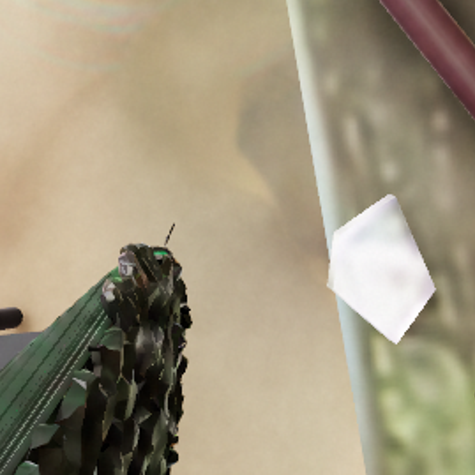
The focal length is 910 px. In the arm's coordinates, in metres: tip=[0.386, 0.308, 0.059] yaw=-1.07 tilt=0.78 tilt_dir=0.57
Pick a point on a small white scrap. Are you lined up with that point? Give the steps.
Small white scrap: pixel (398, 276)
Going straight down, the gripper lands at: (353, 293)
Offset right in the image: about 0.007 m
Offset up in the image: about 0.003 m
Image right, in the arm's axes = (cos(yaw), sin(yaw)) = (cos(-1.07), sin(-1.07)) = (0.480, -0.877)
Image up, in the arm's axes = (-sin(yaw), cos(yaw)) = (0.877, 0.480)
Move = offset right * image right + offset up * image up = 0.007 * (0.480, -0.877) + 0.003 * (0.877, 0.480) = (0.006, -0.005) m
Target = tip + move = (0.386, 0.308) + (0.006, -0.005) = (0.392, 0.303) m
Distance to move = sqrt(0.006^2 + (-0.005)^2) = 0.008 m
Lined up (within 0.02 m)? 0.008 < 0.02, so yes
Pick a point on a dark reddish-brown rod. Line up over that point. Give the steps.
Dark reddish-brown rod: pixel (422, 18)
Going straight down, the gripper lands at: (353, 293)
Offset right in the image: about 0.012 m
Offset up in the image: about 0.045 m
Image right, in the arm's axes = (cos(yaw), sin(yaw)) = (cos(-1.07), sin(-1.07)) = (0.480, -0.877)
Image up, in the arm's axes = (-sin(yaw), cos(yaw)) = (0.877, 0.480)
Move = offset right * image right + offset up * image up = 0.012 * (0.480, -0.877) + 0.045 * (0.877, 0.480) = (0.045, 0.011) m
Target = tip + move = (0.386, 0.308) + (0.045, 0.011) = (0.431, 0.319) m
Distance to move = sqrt(0.045^2 + 0.011^2) = 0.046 m
Lined up already (within 0.02 m)? 0.046 >= 0.02, so no
